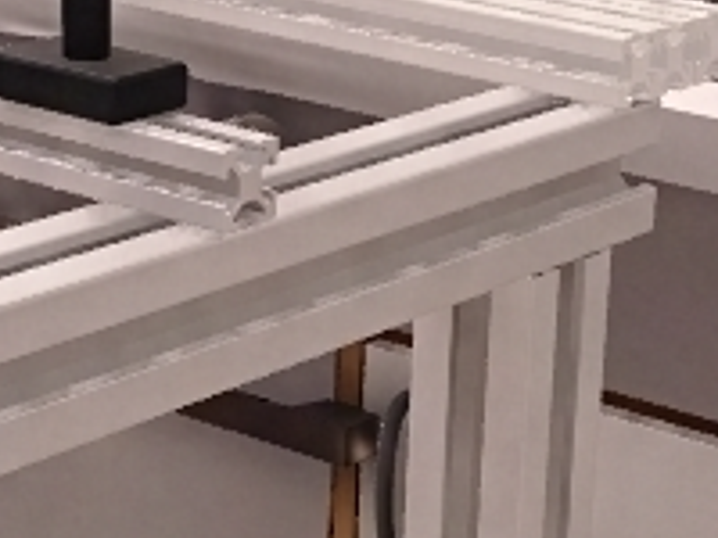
the surface at column 192, row 482 camera range: 43 inches
distance camera to the surface at column 8, row 457: 24 inches
more distant of the surface at column 655, row 493 / the surface at column 339, row 156: the surface at column 655, row 493
lens-to-surface at column 339, row 227 distance: 27 inches
lens-to-surface at column 709, row 525 distance: 37 inches
